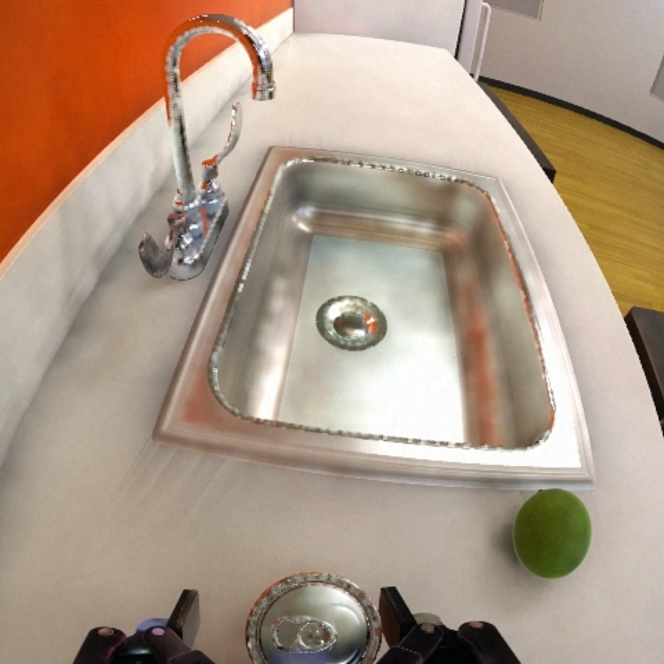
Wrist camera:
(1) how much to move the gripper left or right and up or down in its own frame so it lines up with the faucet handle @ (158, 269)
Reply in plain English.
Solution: To line the gripper up with the faucet handle @ (158, 269) in its own frame, it should move 9.5 centimetres left and 19.1 centimetres up.
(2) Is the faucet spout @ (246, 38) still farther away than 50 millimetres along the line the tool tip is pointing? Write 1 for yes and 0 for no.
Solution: 0
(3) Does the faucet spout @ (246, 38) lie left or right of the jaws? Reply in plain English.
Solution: The faucet spout @ (246, 38) lies to the gripper's left.
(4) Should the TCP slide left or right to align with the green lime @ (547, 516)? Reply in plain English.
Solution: Horizontally, the green lime @ (547, 516) is offset from the gripper to the right.
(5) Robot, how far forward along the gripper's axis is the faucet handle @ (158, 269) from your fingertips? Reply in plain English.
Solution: In the pointing direction, the distance still to close between the jaws and the faucet handle @ (158, 269) is 9.7 centimetres.
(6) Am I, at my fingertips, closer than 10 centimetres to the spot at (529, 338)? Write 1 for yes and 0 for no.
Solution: 0
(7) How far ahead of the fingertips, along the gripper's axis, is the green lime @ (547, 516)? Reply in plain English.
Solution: The along-axis distance from the fingertips to the green lime @ (547, 516) works out to 2.2 centimetres.
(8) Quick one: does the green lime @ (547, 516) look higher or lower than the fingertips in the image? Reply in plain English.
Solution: The green lime @ (547, 516) is higher in the image.
